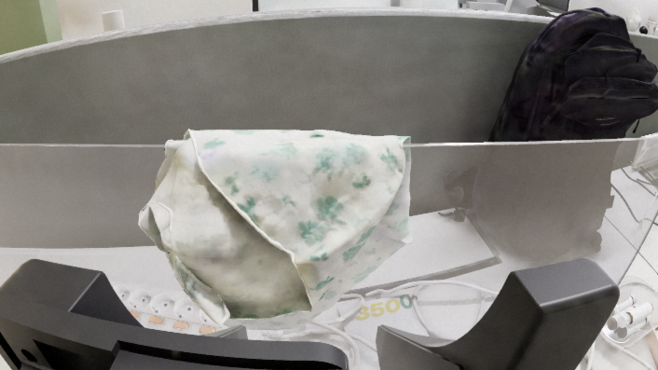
### Sideways move to line up with the green patterned cloth at pixel column 215, row 193, please.
left by 0.049 m

### In the robot's wrist image, does the tool tip move up or down to aim at the green patterned cloth at pixel column 215, row 193?
up

### Is the gripper's aim off the spot at column 257, row 40 by no more than 0.05 m? Yes or no?
no

### Across and up/down, how far is the spot at column 377, row 145 from where the TCP is pointing?
right by 0.033 m, up by 0.067 m

### To aim at the spot at column 313, row 148, must I shift up or down in what my camera sees?
up

